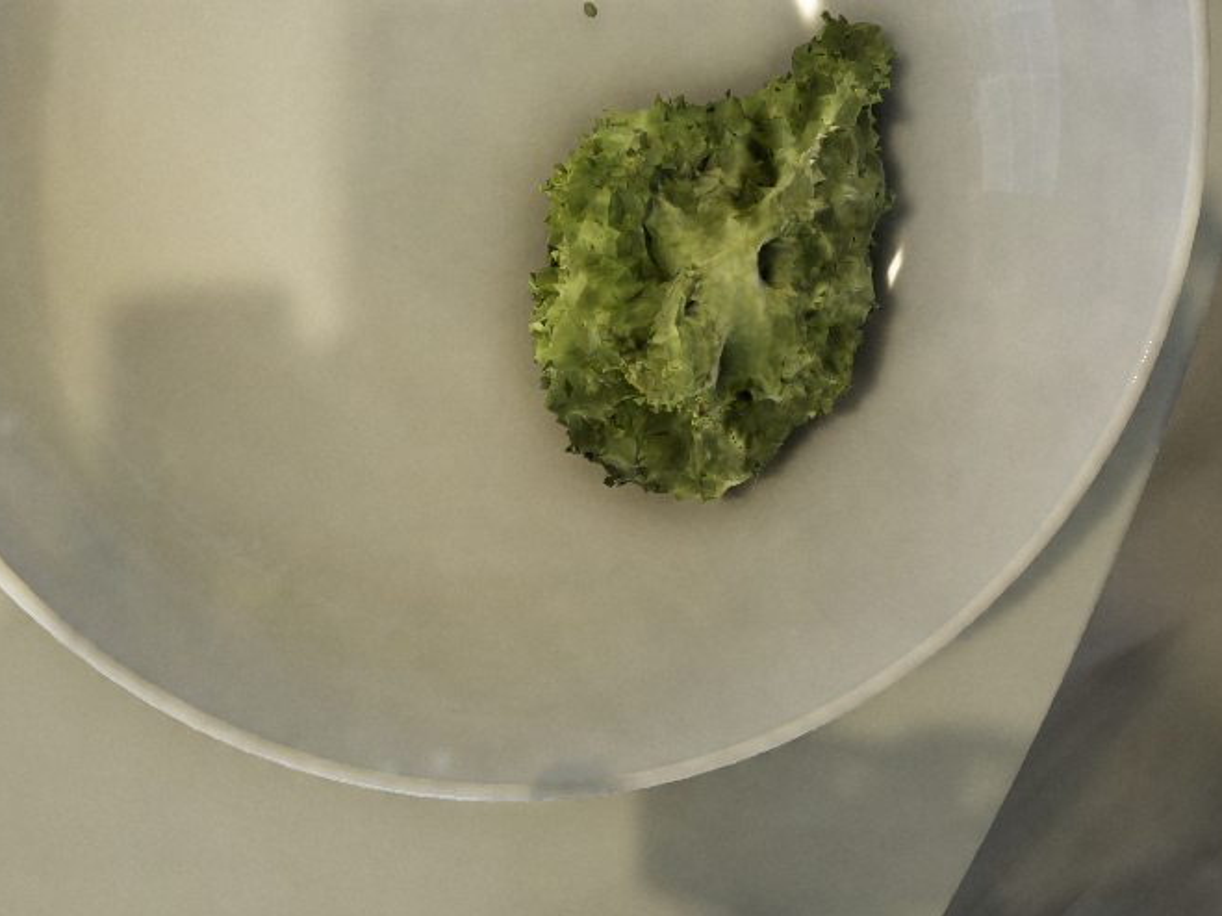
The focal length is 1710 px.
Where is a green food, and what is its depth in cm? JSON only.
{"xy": [712, 323], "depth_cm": 23.6}
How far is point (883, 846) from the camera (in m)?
0.314
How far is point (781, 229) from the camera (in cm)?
24.1
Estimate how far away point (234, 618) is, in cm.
24.8
